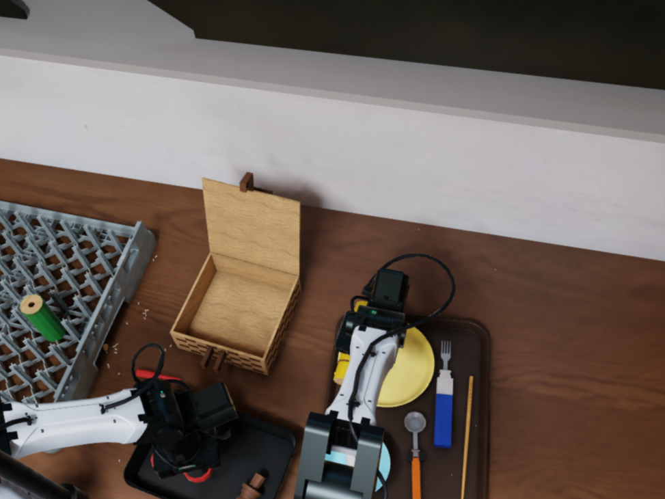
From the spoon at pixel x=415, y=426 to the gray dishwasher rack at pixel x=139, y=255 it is 2.2 ft.
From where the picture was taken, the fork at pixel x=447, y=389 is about 4.4 ft away.
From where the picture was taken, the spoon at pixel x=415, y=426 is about 4.3 ft away.
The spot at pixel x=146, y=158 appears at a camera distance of 5.2 ft.
